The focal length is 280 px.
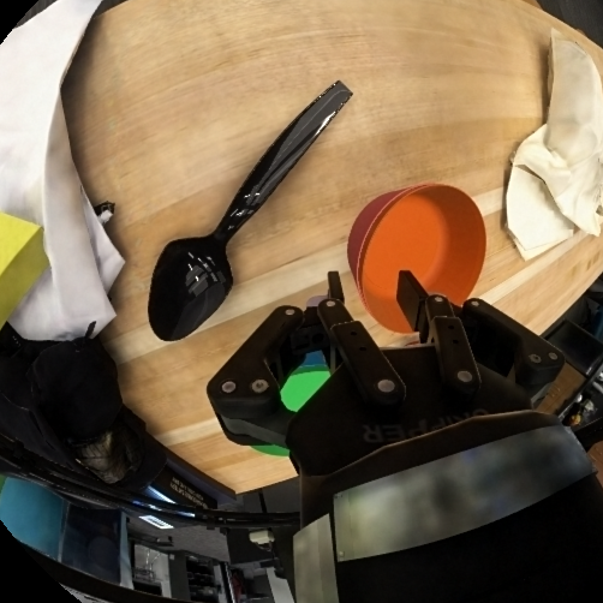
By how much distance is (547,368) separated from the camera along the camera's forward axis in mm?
72

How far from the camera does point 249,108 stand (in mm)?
158

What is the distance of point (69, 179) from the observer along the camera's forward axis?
12.8cm

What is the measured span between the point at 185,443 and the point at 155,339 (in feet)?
0.523

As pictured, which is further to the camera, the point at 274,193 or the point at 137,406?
the point at 137,406

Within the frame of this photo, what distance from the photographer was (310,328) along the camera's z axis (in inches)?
4.76

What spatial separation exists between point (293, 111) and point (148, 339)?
22.0 cm

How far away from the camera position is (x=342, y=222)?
214mm

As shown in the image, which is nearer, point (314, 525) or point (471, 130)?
point (314, 525)

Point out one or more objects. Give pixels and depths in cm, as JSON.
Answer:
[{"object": "yellow wedge", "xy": [19, 258], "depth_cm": 11.0}, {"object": "black spoon", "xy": [183, 293], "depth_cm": 19.6}, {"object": "cream cloth", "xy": [565, 173], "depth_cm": 19.0}]

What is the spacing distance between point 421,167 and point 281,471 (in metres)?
0.430

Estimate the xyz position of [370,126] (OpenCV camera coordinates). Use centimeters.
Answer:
(5.2, -13.6, 18.1)

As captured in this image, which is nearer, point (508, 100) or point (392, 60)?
point (392, 60)

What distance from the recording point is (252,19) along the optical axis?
0.122m

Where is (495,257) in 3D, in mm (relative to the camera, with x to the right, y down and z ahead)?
(235, -50, 276)

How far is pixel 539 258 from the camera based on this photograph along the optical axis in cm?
30.5

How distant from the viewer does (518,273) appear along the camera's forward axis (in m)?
0.302

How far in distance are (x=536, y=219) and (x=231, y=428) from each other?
393 mm
